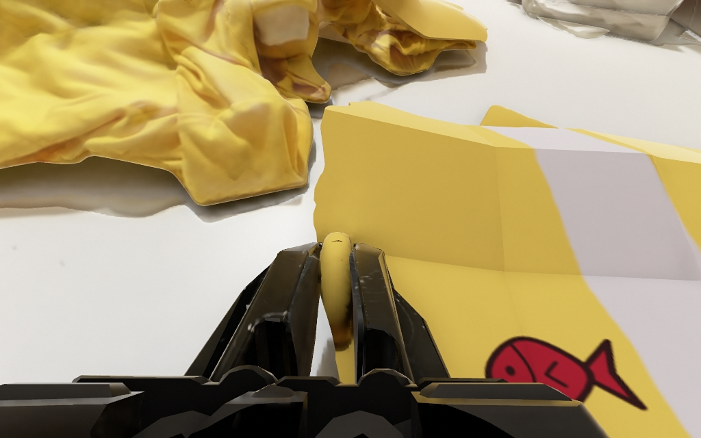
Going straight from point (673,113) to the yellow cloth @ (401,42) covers 0.227 meters.
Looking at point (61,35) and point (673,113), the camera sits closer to point (61,35).
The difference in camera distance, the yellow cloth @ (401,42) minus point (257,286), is 0.173 meters.
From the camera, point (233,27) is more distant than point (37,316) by 0.055 meters.
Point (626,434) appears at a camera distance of 0.079 meters.
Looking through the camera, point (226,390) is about 0.024 meters away.
